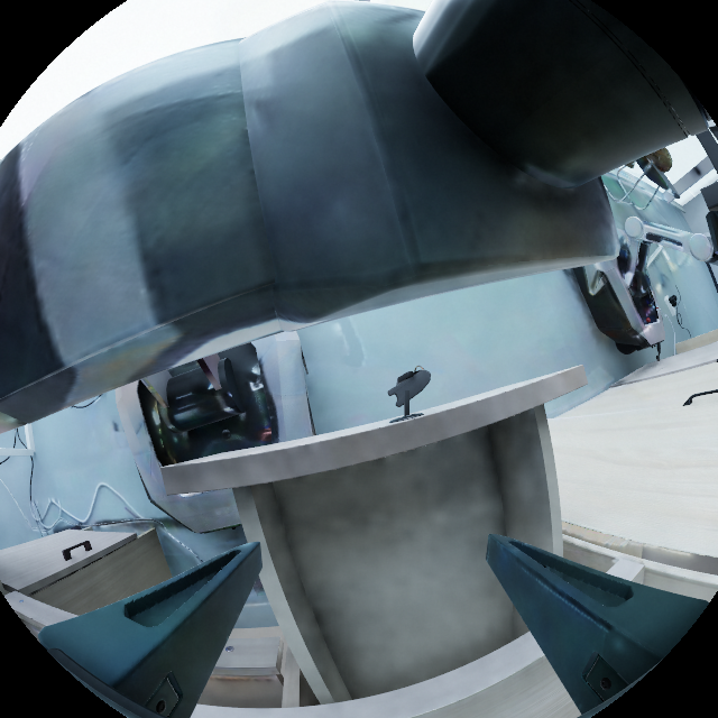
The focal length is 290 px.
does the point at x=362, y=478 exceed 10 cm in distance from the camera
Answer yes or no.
yes
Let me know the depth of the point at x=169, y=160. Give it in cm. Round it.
7
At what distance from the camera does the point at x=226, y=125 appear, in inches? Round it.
3
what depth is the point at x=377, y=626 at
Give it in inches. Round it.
8
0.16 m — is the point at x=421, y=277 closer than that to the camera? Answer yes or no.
yes
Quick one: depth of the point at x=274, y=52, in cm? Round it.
6
